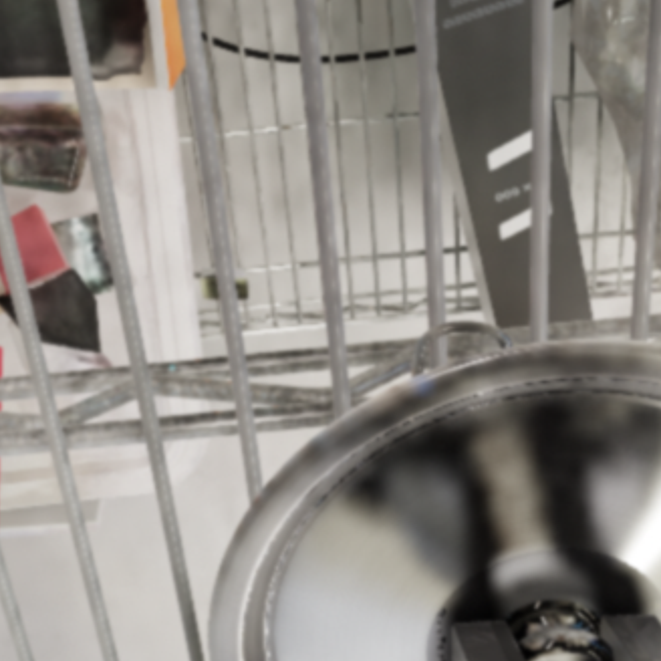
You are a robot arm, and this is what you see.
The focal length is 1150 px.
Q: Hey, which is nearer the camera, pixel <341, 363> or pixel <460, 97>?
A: pixel <341, 363>
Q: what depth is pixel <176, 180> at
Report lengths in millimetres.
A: approximately 644 mm
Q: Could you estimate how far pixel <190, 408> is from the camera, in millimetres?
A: approximately 711 mm
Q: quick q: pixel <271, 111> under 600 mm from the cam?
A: no
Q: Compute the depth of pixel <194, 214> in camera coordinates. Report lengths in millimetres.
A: approximately 973 mm
